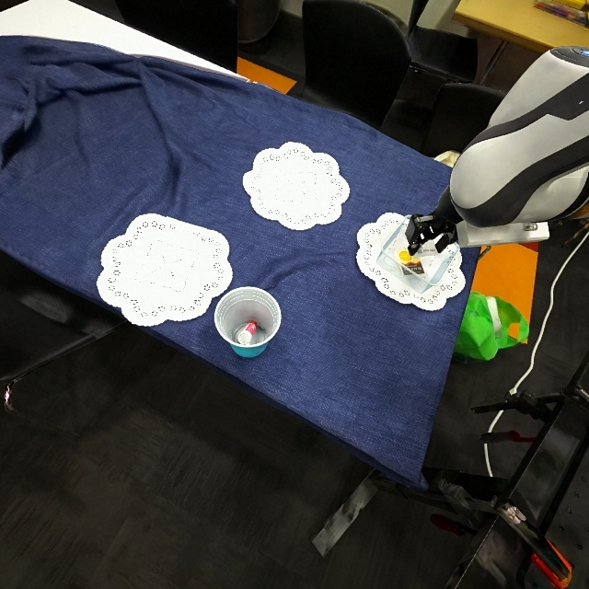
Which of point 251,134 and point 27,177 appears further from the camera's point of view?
point 251,134

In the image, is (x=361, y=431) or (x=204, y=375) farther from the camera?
(x=204, y=375)

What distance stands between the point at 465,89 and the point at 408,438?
1.04m

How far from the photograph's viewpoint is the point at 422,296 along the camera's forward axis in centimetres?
63.6

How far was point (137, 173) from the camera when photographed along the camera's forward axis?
0.70 metres

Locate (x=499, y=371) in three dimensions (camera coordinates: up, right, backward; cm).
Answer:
(-35.0, 93.3, -138.9)

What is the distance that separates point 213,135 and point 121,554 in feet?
4.23

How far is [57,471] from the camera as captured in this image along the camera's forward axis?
3.407 ft

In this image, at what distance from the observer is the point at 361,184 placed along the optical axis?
0.77 metres

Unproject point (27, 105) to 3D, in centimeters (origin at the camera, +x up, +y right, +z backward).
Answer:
(45.3, -64.1, -73.1)

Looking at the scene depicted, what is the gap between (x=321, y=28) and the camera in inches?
45.37

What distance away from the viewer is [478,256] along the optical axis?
27.88 inches

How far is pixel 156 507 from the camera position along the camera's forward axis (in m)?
1.03

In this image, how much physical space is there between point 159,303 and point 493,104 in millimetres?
1113

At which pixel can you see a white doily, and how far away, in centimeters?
[200,278], 59.8 centimeters

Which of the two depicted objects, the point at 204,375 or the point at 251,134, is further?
the point at 204,375

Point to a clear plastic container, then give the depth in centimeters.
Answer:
(394, 269), 62.9 centimeters

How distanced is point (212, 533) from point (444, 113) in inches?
63.02

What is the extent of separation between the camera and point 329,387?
1.759ft
